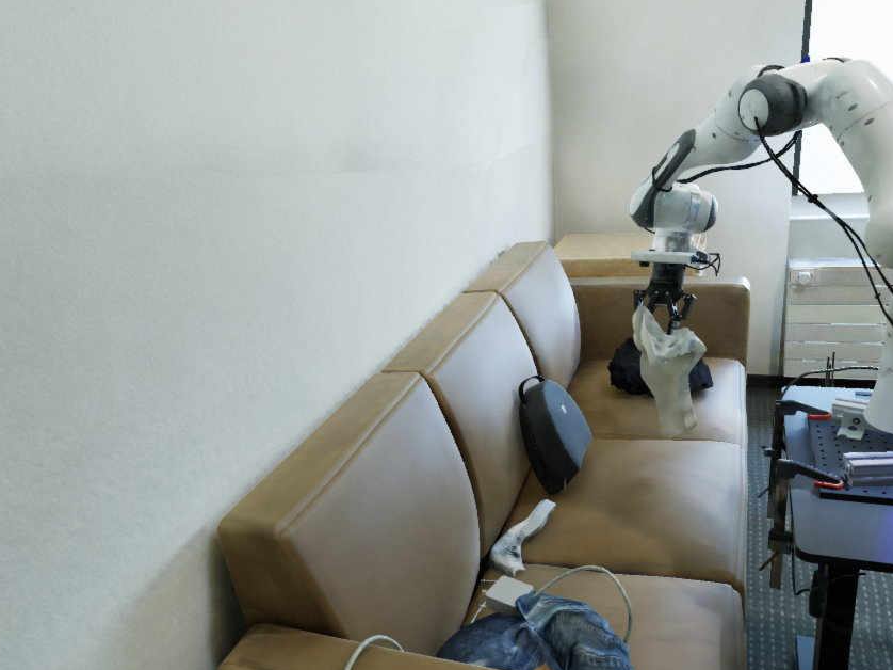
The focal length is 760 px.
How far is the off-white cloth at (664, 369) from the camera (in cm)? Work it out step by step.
Real size ≈ 13.9 cm
Opposite edges: (640, 374), (695, 363)
Size in pixels = sqrt((695 - 640)^2 + (374 - 363)^2) = 56 px
Distance from the camera = focal length * real size / size in pixels = 760 * 13.9 / 56 = 188.6 cm
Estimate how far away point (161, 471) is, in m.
1.069
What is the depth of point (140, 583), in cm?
104.0
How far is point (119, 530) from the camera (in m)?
1.001
